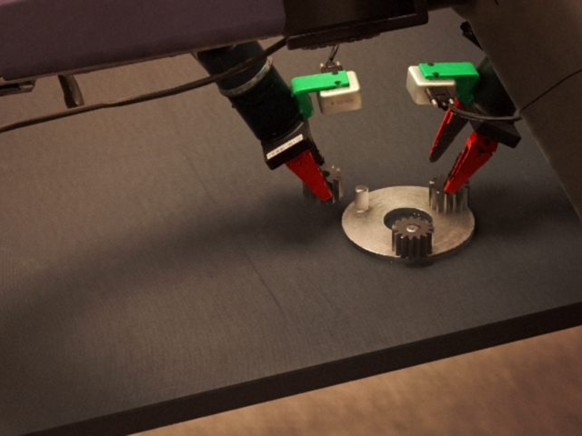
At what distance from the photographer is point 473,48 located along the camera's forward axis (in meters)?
2.06

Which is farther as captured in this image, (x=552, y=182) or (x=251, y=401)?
(x=552, y=182)

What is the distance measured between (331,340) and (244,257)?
0.17m

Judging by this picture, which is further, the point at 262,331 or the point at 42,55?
the point at 262,331

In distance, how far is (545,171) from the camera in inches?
70.89

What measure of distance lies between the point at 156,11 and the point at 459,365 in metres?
1.81

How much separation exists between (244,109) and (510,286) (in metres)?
0.32

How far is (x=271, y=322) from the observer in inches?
62.13

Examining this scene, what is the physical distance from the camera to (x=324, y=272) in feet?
5.40

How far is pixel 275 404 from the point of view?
9.477ft

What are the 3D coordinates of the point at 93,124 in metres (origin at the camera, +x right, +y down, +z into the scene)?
(-0.231, -0.109, 1.917)

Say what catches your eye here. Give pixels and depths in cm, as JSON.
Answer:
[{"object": "silver planetary gear", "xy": [411, 242], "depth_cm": 163.6}, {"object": "silver carrier plate", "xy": [448, 237], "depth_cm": 168.0}]

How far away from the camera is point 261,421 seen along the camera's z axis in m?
2.85

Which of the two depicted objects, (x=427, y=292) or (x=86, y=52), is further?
(x=427, y=292)

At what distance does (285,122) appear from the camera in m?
1.65

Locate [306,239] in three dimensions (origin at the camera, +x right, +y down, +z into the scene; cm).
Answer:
(1.6, 2.2, 170.0)

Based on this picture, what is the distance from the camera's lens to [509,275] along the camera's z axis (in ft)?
5.36

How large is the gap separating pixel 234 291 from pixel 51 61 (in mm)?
397
